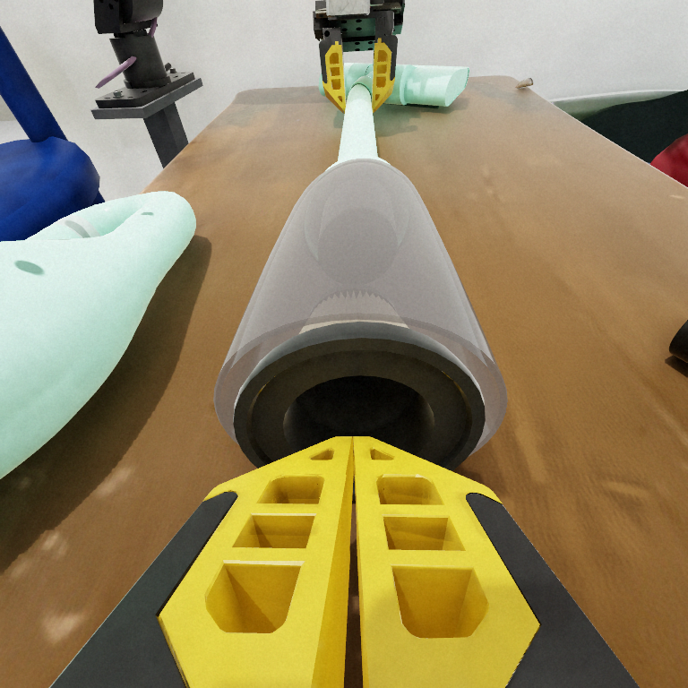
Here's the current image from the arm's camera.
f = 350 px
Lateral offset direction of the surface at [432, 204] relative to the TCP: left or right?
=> Should be right.
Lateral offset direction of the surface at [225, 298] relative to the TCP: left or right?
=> Should be left.
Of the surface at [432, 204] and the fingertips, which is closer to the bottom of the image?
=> The fingertips are closer to the bottom edge than the surface at [432, 204].
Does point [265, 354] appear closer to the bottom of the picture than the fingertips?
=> No.
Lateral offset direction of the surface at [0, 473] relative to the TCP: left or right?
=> Should be left.
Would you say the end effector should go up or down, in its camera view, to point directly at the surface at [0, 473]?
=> The gripper should go down.
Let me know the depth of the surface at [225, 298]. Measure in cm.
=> Roughly 20.9 centimetres.
